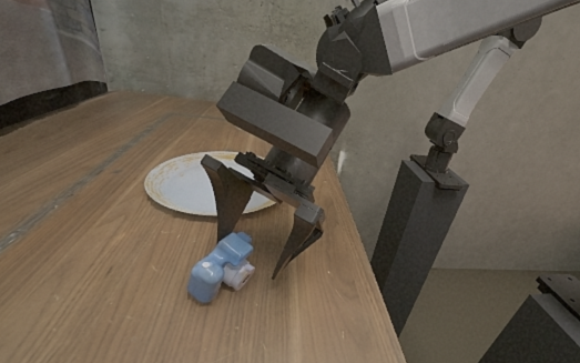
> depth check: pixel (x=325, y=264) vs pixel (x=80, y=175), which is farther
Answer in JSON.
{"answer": "pixel (x=80, y=175)"}
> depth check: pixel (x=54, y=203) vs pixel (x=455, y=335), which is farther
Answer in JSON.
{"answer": "pixel (x=455, y=335)"}
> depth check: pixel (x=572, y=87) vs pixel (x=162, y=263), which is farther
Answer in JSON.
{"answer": "pixel (x=572, y=87)"}
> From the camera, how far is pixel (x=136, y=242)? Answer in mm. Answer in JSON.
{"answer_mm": 402}
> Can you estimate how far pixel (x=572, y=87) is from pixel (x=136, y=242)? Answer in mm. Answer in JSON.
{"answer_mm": 1708}
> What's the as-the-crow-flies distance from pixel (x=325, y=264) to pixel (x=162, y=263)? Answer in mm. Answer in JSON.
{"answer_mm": 211}
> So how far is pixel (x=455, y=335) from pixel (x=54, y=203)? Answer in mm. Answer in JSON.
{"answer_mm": 1539}
